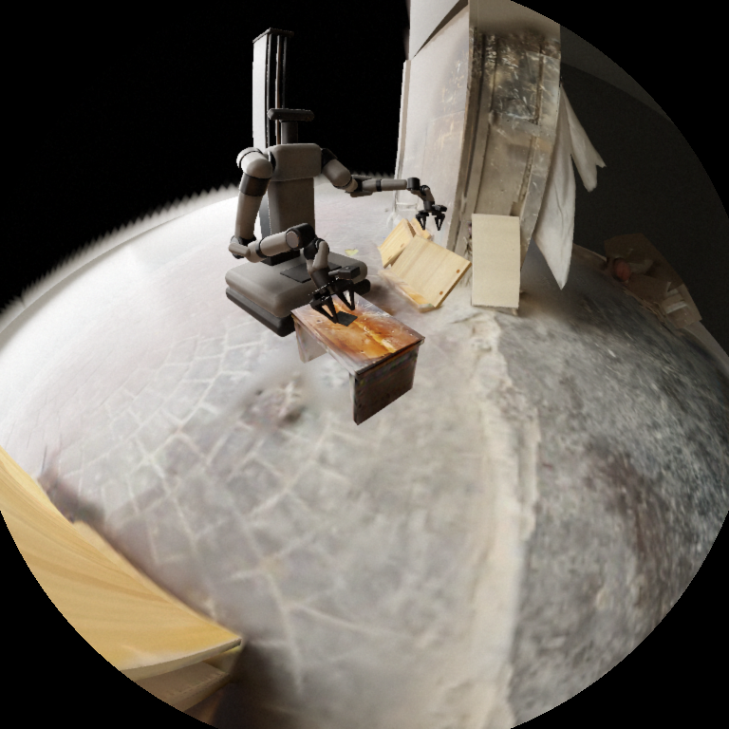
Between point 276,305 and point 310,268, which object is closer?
point 310,268

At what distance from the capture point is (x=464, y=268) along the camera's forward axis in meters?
1.058

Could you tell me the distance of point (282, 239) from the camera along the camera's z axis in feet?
2.143

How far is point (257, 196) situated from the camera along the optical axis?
654 mm

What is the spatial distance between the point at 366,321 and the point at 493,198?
0.864 metres

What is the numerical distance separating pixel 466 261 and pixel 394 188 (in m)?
0.480

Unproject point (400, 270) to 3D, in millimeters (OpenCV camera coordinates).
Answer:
(190, -504, 1377)

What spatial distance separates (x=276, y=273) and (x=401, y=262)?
707 millimetres

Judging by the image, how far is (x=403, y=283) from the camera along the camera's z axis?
132.0 cm

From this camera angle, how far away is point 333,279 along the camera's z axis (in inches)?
26.75

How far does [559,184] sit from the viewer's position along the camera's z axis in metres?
0.775

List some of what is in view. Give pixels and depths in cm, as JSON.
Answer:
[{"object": "pale beige leaning board", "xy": [487, 270], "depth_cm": 104.2}, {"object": "small stained furniture", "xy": [384, 374], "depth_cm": 67.9}, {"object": "white hanging cloth", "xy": [561, 180], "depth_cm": 76.1}]

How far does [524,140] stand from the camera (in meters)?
0.717

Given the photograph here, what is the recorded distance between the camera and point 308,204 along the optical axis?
878 mm

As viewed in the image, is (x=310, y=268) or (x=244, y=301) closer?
(x=310, y=268)

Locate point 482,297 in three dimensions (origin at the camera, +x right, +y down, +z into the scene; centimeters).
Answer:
(51.2, -29.0, 107.2)

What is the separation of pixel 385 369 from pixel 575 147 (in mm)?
1297

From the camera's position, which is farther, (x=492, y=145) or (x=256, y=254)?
(x=492, y=145)
